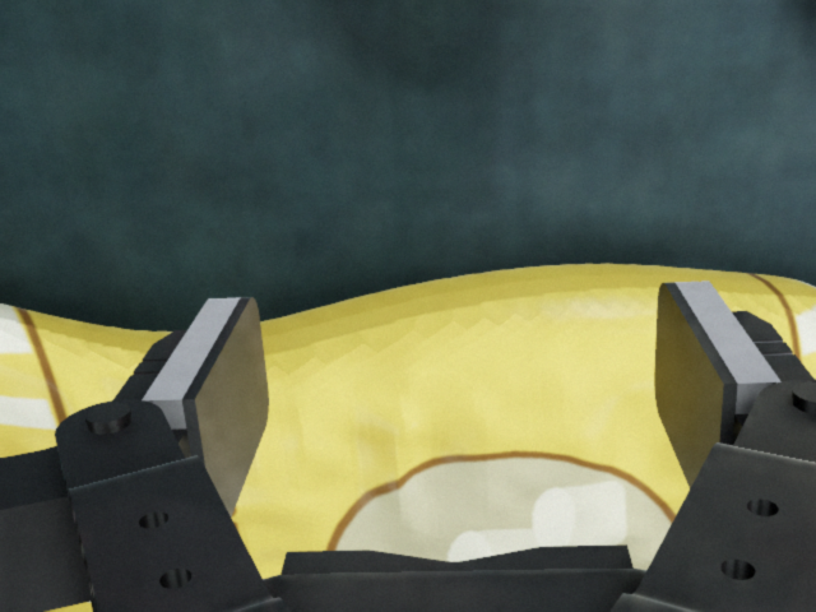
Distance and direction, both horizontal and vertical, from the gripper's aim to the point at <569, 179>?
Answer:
26 mm right; 5 mm up.
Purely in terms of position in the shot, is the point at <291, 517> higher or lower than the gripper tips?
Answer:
Lower.
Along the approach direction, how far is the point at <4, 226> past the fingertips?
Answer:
About 90 mm.
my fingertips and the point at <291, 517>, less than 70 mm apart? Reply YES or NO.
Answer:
NO.
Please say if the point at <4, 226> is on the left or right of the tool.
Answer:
Left.
